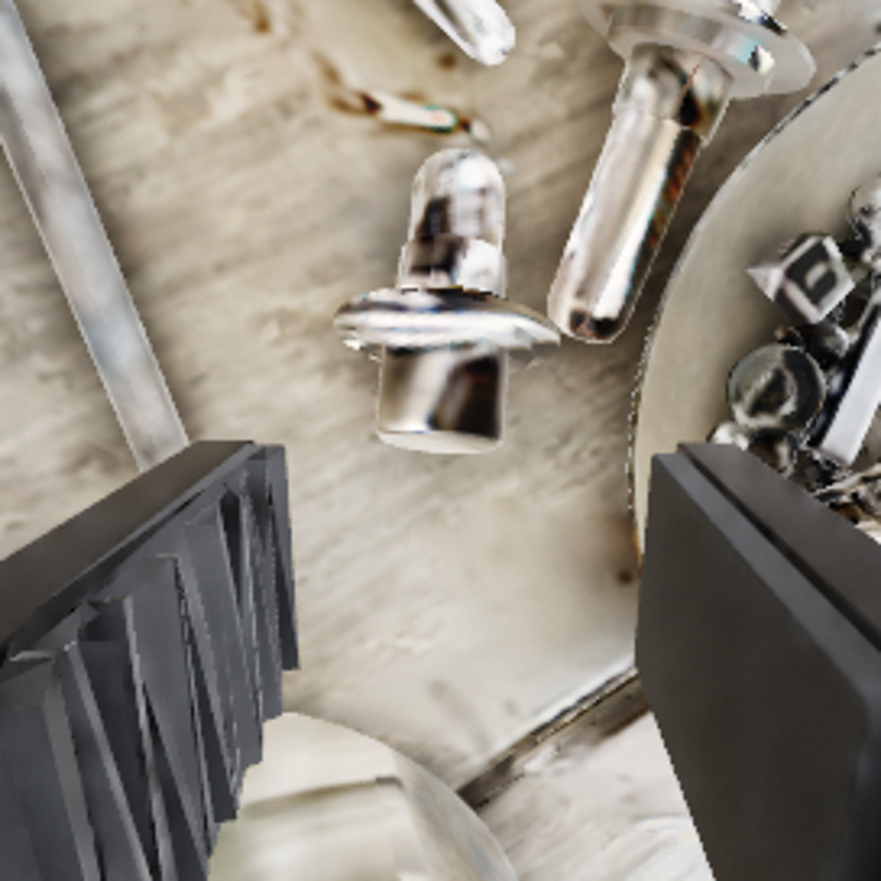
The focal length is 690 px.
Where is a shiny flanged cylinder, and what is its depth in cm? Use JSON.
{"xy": [412, 325], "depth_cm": 10.8}
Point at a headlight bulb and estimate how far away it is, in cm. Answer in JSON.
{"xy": [678, 79], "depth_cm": 11.4}
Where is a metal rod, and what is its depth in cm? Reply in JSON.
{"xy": [150, 435], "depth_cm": 11.7}
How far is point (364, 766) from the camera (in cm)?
13.7
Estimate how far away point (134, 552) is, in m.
0.049
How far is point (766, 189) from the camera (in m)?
0.134
